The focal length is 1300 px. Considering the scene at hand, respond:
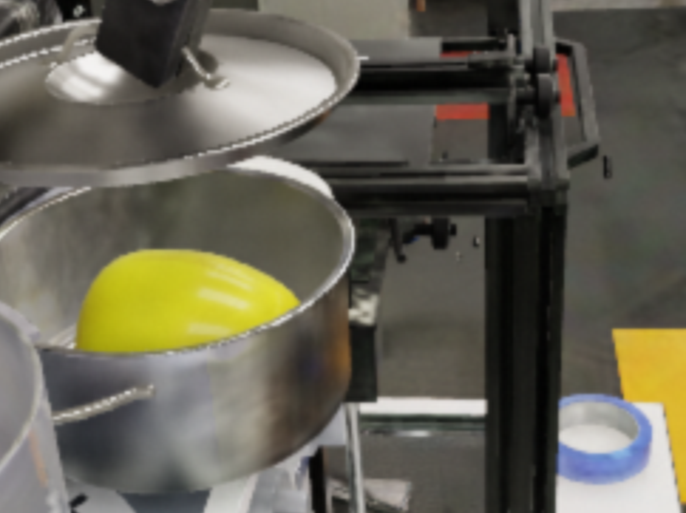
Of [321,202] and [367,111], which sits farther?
[367,111]

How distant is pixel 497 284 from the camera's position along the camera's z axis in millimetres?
680

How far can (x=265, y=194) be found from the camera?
44.8cm

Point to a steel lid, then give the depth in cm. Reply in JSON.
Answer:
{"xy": [69, 134], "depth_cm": 31.3}

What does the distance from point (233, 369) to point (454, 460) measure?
30.01 inches

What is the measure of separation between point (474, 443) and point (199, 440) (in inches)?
30.45

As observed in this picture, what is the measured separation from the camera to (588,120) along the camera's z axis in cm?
83.4

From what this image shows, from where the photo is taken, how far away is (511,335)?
69.5cm

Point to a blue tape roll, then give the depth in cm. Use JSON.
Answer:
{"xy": [568, 409], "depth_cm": 125.1}

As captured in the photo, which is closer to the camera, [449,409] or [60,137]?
[60,137]

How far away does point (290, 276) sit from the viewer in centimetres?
45.8

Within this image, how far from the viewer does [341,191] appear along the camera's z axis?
2.168ft

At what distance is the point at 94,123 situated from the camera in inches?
12.41

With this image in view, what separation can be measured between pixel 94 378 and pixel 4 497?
0.323 feet

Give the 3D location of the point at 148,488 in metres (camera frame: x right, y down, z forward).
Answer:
(-0.057, 0.069, 0.379)

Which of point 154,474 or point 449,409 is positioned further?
point 449,409

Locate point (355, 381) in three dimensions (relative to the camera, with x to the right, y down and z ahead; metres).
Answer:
(0.007, 0.070, 0.730)

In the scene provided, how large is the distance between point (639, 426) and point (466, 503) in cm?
24.0

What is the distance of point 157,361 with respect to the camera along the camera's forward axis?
35.5cm
